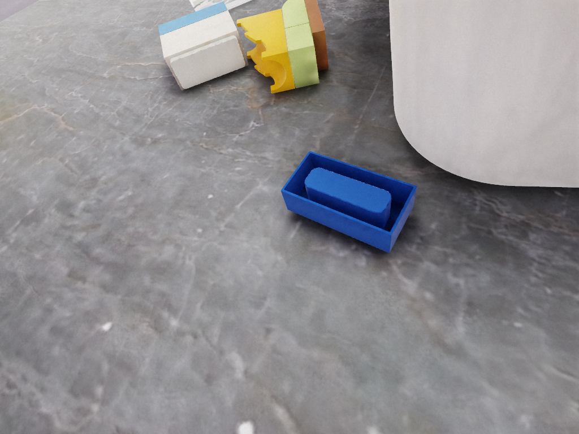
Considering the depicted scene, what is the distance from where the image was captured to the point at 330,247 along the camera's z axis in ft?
0.612

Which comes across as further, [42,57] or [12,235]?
[42,57]

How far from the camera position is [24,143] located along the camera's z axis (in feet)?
0.989

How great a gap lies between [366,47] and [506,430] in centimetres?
26.9

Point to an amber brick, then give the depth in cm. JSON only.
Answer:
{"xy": [271, 64], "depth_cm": 28.1}

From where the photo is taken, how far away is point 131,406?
162 mm

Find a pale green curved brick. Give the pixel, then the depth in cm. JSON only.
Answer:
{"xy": [297, 34], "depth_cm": 24.9}

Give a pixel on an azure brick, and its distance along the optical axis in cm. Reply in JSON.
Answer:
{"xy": [161, 28], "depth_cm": 29.8}

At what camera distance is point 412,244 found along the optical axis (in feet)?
0.585

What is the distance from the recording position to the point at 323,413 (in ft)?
0.476

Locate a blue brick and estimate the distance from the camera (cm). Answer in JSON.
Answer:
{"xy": [381, 214], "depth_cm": 16.6}

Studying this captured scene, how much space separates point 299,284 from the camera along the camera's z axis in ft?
0.586

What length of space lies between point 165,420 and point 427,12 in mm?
206

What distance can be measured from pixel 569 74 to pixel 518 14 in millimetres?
29

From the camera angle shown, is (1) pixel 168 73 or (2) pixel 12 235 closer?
(2) pixel 12 235

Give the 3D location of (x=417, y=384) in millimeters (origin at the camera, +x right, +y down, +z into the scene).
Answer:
(55, 72, 144)

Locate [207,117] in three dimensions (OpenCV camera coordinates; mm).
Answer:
(-66, -80, 270)

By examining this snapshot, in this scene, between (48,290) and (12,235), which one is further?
(12,235)

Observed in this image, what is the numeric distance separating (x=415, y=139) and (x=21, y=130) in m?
0.347

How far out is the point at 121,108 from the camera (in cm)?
30.1

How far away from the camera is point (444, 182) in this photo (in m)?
0.195
